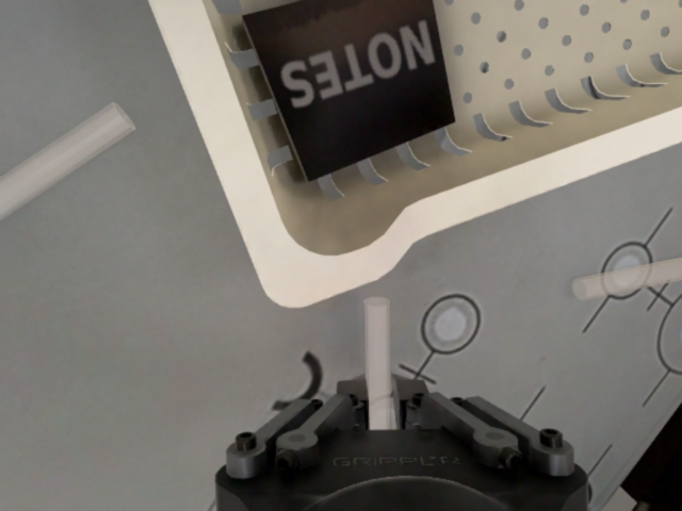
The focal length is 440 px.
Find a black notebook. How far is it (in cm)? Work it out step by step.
Position in the image: (384, 60)
Edge pixels: (272, 99), (438, 33)
Span in the image = √((438 − 272)² + (99 − 33)²) = 179 px
Actual span ≈ 7.7 cm
Distance = focal length × actual span ÷ span in the image = 440 × 7.7 ÷ 179 = 18.9 cm
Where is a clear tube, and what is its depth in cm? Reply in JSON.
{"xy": [62, 165], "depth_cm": 17.5}
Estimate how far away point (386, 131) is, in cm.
19.6
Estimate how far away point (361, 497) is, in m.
0.082
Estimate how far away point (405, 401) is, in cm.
16.6
